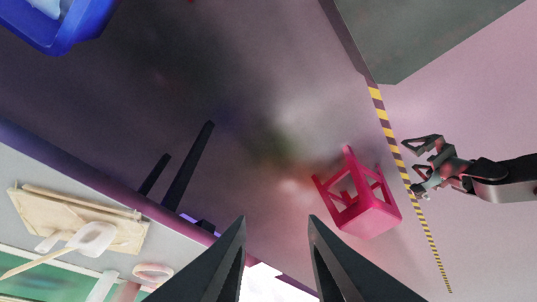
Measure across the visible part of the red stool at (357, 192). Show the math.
Real size ≈ 45.7 cm
Opposite edges: (327, 208), (385, 178)
Size in the image = √((385 - 327)² + (208 - 178)²) = 65 px
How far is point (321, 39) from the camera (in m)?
0.881
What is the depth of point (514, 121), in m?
1.159
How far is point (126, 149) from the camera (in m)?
1.277
